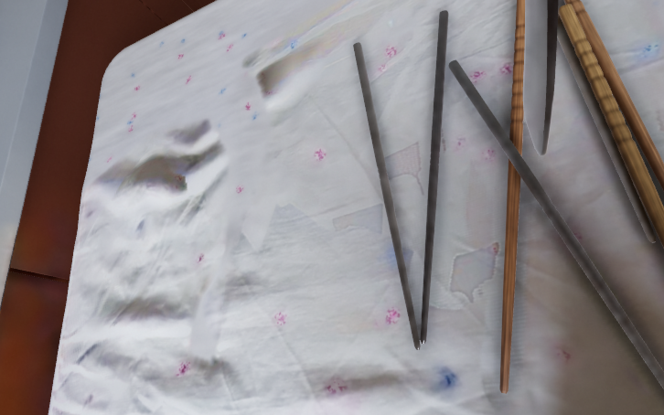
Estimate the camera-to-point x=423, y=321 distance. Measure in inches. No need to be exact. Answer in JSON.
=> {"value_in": 10}
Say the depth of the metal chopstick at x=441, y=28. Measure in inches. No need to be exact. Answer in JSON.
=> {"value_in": 12}
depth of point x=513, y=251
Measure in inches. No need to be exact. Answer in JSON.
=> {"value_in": 9}
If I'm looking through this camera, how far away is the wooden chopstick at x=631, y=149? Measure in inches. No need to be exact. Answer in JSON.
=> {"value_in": 9}
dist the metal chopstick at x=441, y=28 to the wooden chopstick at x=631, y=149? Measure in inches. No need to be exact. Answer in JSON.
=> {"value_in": 6}
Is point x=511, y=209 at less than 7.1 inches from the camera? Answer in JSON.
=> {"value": false}
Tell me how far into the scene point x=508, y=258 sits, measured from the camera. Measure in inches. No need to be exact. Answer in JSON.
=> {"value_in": 9}
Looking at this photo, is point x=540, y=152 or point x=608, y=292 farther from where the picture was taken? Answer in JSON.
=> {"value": "point x=608, y=292"}
